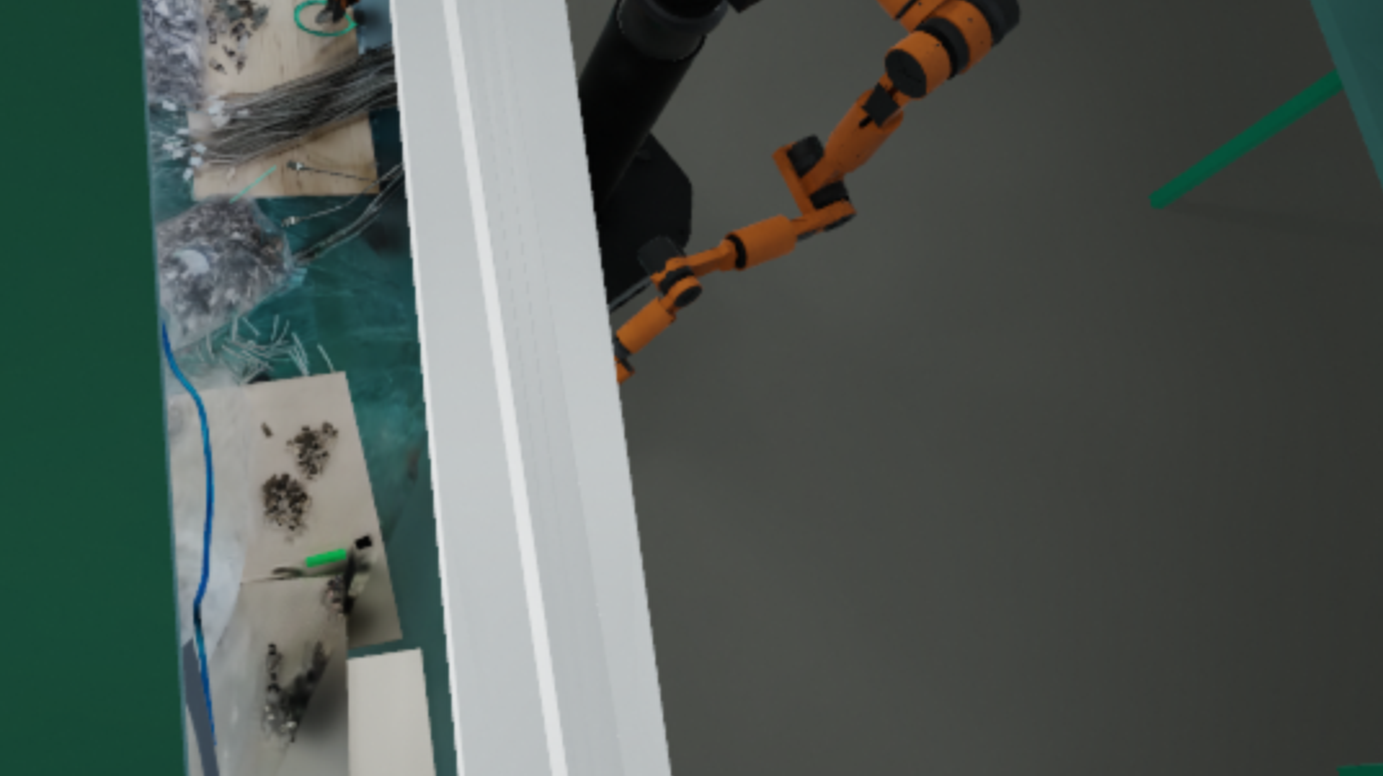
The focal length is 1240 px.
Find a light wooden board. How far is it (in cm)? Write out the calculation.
Position in the image: (267, 58)
Opposite edges: (206, 47), (355, 34)
Apparent span = sqrt((355 - 206)**2 + (47 - 34)**2) = 150 px
True span ~ 25.1 cm
Depth = focal length * true span / apparent span = 1240 * 25.1 / 150 = 207.5 cm
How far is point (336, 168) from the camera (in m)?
2.045
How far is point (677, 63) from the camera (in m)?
1.981
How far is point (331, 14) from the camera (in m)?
2.098
